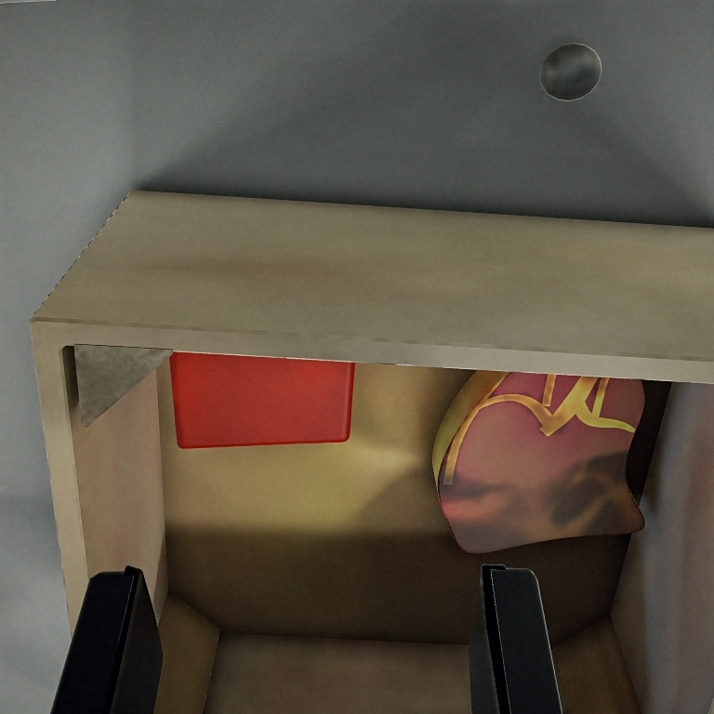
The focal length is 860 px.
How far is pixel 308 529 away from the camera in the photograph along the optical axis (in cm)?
22.5

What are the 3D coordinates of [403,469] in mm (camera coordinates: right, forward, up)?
(12, 216, -28)

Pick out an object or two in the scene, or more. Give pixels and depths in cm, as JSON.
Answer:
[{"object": "toy food", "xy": [512, 452], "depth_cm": 19.9}]

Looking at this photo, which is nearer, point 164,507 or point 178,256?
point 178,256

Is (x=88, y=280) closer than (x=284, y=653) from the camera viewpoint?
Yes

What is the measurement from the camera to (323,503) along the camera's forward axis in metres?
0.221

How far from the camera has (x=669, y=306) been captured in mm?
152

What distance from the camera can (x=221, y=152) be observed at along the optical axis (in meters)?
0.184

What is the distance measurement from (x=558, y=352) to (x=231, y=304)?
0.053 m

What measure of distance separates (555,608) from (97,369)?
157 mm

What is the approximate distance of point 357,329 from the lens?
13.6 centimetres

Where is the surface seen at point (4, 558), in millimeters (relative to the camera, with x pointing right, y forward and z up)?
(-97, 236, -56)

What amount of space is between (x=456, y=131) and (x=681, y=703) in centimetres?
13.4

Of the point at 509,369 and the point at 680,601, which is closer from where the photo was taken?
the point at 509,369

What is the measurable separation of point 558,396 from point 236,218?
0.081m

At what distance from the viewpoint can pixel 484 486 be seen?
204 mm

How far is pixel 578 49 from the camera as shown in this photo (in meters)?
0.171

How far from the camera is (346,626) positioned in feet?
0.792
